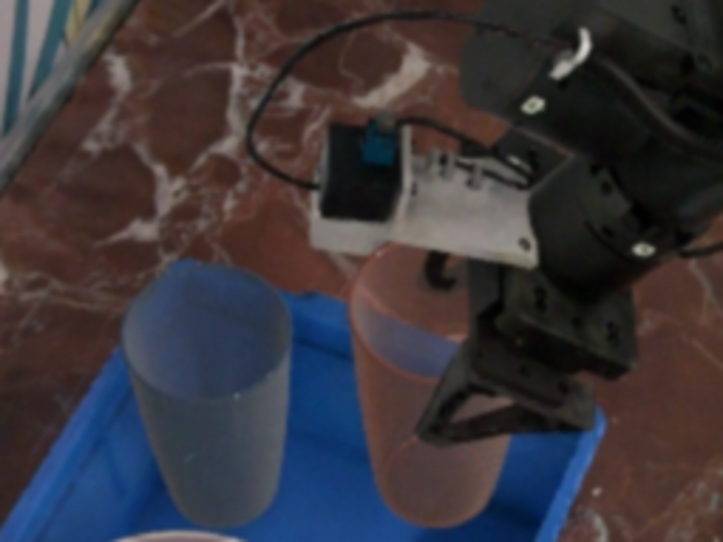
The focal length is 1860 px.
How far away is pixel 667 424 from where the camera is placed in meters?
1.035

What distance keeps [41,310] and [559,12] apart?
0.514m

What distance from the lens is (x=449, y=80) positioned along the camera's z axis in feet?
3.926

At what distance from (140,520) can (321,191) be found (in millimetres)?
324

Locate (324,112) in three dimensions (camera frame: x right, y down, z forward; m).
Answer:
(-0.023, -0.101, 1.180)

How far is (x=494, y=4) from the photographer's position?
695mm

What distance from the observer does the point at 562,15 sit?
651mm

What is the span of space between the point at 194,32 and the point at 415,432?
48.9 cm

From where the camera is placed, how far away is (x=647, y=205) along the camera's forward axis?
28.24 inches

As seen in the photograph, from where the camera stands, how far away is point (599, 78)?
25.94 inches

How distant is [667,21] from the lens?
66.6 centimetres

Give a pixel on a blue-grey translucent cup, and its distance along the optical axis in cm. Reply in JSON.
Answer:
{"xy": [231, 444], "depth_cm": 90.6}

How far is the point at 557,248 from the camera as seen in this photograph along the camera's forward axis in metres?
0.746

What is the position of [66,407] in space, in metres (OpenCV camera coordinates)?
(-0.166, 0.076, 1.043)
